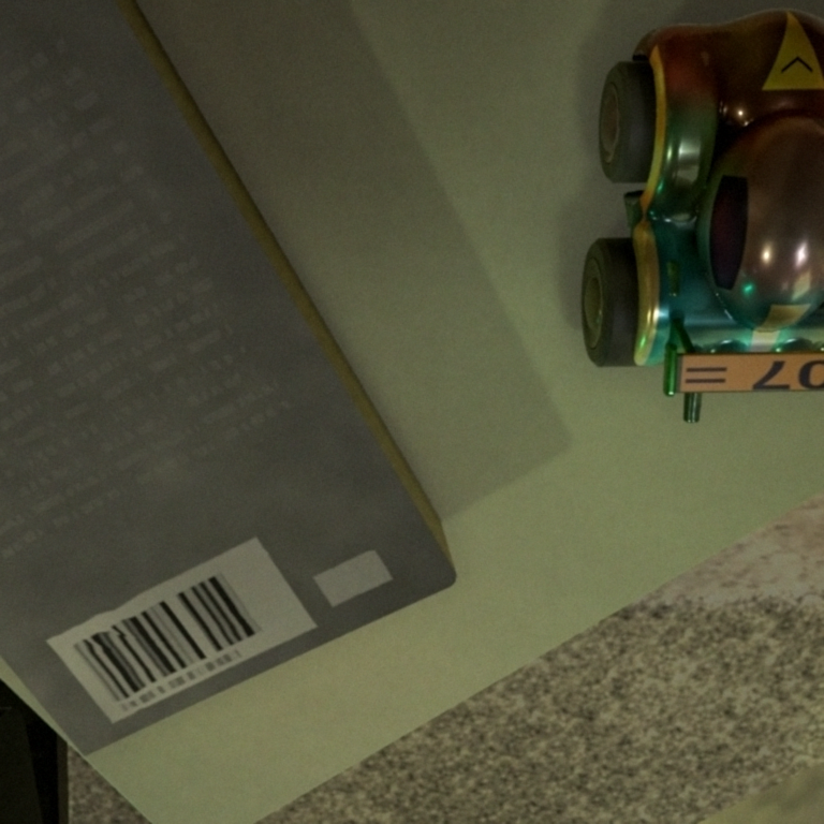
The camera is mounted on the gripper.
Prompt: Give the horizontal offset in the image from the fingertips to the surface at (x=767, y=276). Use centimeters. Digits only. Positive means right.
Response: 5.8

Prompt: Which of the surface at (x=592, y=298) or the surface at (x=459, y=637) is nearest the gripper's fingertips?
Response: surface at (x=592, y=298)

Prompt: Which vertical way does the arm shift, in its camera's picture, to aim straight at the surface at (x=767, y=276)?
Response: up

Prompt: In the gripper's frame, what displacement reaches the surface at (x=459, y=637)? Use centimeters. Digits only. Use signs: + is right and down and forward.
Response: [0.3, 8.4, 13.5]

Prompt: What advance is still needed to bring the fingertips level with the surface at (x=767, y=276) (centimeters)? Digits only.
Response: 9.1

